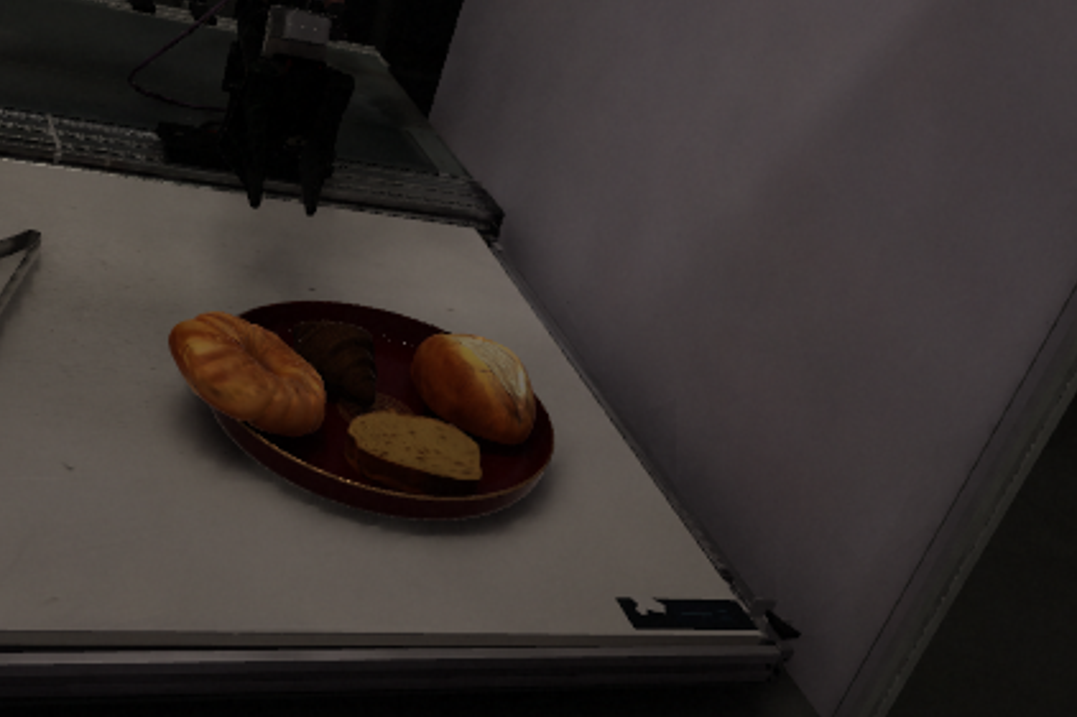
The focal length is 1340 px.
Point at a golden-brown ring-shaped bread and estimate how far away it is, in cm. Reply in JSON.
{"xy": [228, 348], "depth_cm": 101.9}
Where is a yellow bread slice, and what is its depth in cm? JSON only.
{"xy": [455, 470], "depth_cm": 105.5}
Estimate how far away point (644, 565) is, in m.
1.07
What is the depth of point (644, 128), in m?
1.39
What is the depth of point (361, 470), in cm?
104.7
